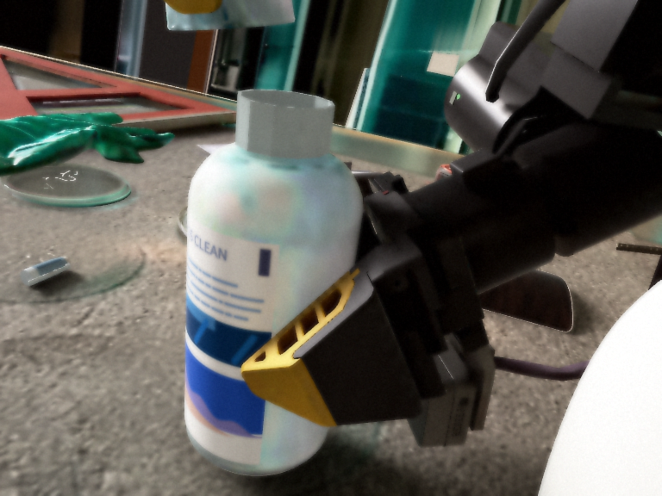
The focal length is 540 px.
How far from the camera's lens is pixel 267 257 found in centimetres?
20.1

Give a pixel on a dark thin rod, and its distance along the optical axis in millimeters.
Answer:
[652, 250], 663 millimeters

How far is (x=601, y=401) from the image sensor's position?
0.075m

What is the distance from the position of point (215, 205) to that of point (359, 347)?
0.075 meters

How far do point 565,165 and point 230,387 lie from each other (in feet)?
0.563

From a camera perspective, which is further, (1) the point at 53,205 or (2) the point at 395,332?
(1) the point at 53,205

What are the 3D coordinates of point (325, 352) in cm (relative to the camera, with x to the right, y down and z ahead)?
(-0.2, 3.7, 19.1)

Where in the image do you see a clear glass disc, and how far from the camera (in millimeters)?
[87, 185], 573 millimeters

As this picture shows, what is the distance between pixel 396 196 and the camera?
24.0 centimetres

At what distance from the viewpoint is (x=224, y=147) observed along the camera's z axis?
0.727 feet

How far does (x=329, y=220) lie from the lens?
0.204 meters

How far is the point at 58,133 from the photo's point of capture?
693 millimetres

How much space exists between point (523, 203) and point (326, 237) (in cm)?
8.8

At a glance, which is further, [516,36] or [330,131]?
[516,36]

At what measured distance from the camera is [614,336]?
8.0 centimetres

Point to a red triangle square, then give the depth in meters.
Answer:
[21, 98], 0.848 meters

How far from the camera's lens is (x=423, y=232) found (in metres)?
0.209

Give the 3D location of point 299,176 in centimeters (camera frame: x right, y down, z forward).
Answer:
(-1.2, -2.7, 20.2)

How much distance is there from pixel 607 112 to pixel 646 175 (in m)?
0.041

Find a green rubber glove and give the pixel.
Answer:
(31, 138)

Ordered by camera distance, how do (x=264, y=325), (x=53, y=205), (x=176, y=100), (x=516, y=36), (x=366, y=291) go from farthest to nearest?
1. (x=176, y=100)
2. (x=53, y=205)
3. (x=516, y=36)
4. (x=264, y=325)
5. (x=366, y=291)
